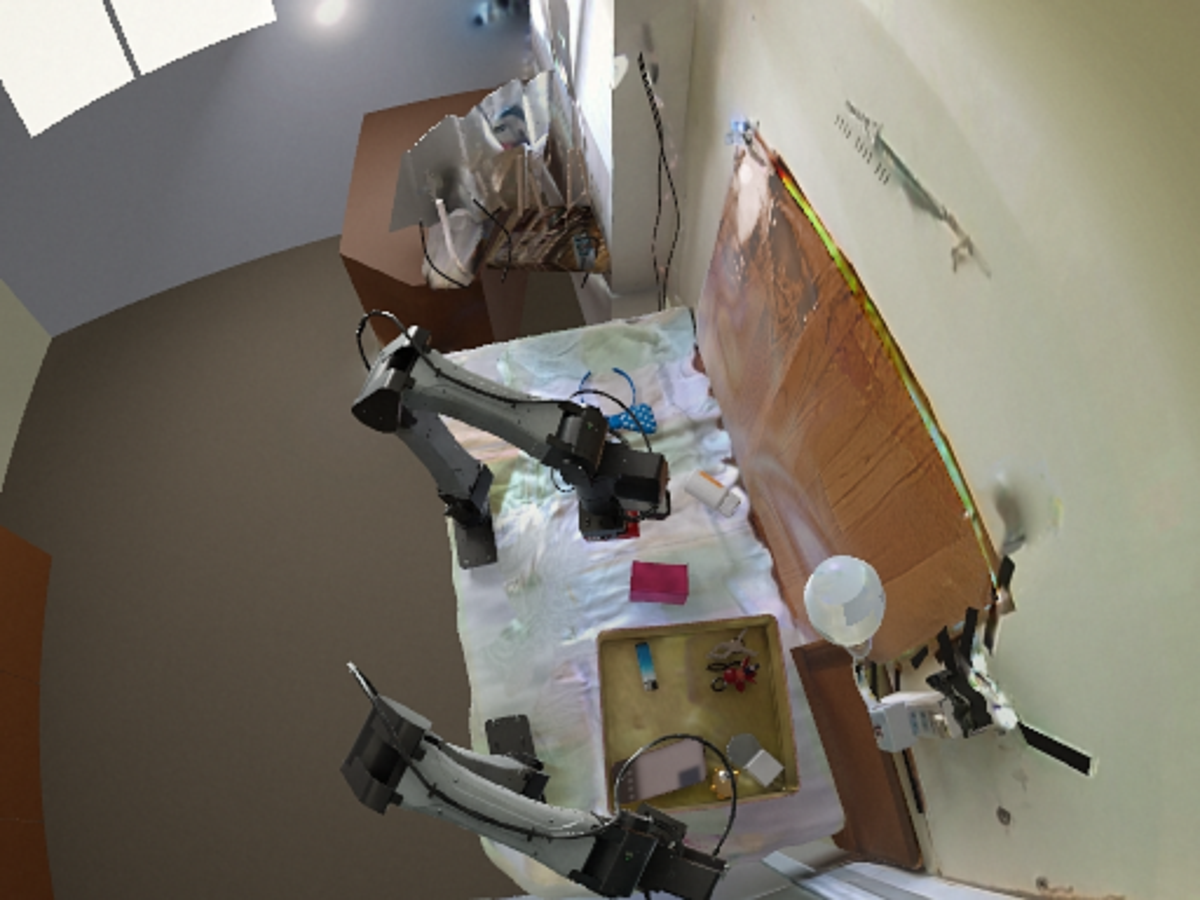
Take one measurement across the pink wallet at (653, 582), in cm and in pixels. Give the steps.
Physical size: about 9.6 cm
Edge pixels: (630, 581), (689, 584)
Size in the image = sqrt((689 - 630)^2 + (584 - 581)^2) = 59 px
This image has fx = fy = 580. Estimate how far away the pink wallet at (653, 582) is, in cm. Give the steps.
Depth = focal length * physical size / size in the image = 580 * 9.6 / 59 = 94.4 cm
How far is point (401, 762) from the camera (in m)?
0.448
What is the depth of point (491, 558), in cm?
96.1
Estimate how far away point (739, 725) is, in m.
0.841
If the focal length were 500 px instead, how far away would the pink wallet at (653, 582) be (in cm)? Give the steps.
Depth = focal length * physical size / size in the image = 500 * 9.6 / 59 = 81.4 cm
